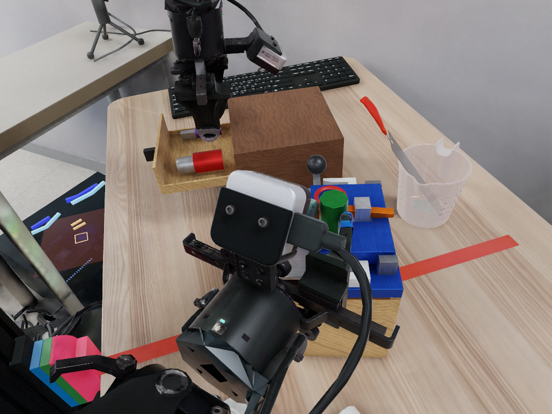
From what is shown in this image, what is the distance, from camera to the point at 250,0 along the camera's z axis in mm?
1048

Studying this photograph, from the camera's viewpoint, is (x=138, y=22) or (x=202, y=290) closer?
(x=202, y=290)

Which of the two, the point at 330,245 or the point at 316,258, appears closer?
the point at 330,245

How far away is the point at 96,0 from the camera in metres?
1.043

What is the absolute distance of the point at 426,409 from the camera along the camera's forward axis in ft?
1.258

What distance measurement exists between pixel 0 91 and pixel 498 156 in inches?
49.88

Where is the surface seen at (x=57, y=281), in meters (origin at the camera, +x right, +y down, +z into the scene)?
(-0.580, 0.198, 1.051)

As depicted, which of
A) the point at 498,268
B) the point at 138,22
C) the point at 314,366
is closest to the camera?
the point at 314,366

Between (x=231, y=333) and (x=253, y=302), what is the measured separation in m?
0.023

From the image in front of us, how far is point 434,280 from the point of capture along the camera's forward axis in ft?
1.609

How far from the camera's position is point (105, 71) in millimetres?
1019

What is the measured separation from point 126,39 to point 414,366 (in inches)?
46.55

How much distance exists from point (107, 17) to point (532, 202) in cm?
125.7

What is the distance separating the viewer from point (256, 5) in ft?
3.448

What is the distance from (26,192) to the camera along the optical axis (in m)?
1.896

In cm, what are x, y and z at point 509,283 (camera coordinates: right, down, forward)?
(28.3, 9.3, 48.0)

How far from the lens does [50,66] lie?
107.5cm
